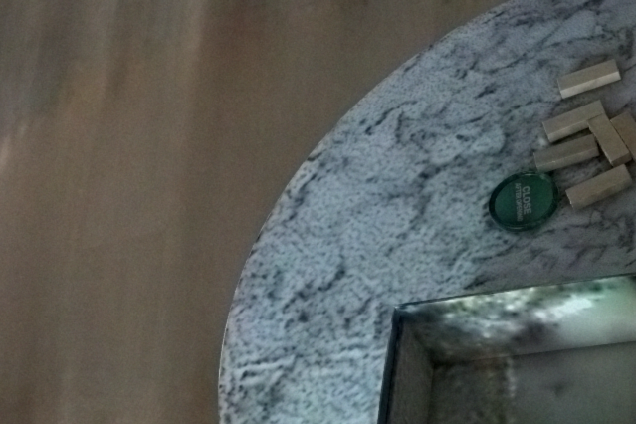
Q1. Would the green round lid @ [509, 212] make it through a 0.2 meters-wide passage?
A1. Yes.

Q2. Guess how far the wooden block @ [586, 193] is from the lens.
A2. 1.82 meters.

